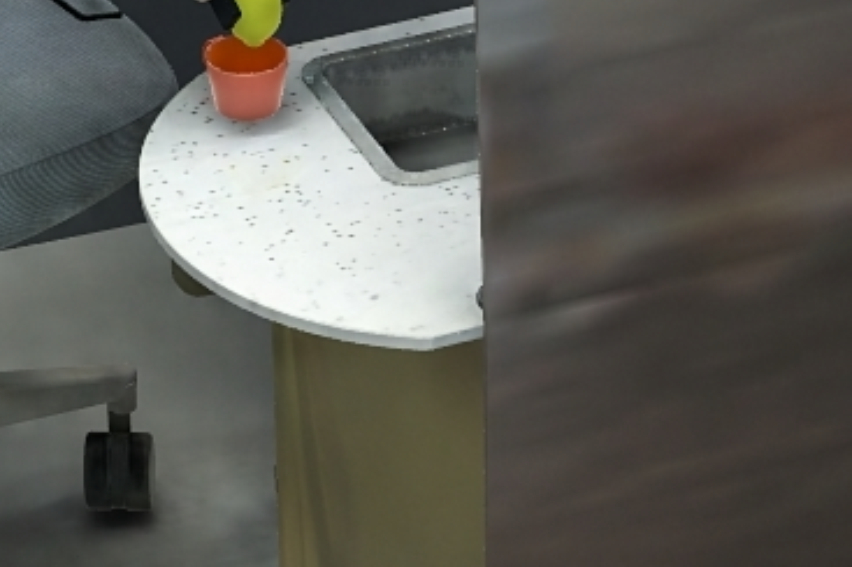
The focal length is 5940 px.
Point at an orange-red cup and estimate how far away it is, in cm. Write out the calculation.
Location: (237, 98)
Edge pixels: (209, 77), (284, 77)
Apparent size = 284 - 209 = 75 px
Real size ≈ 5.2 cm
Depth = focal length * real size / apparent size = 5940 * 5.2 / 75 = 411.8 cm
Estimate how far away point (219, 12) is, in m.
4.087
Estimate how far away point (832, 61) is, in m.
3.870
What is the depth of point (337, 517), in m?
4.260
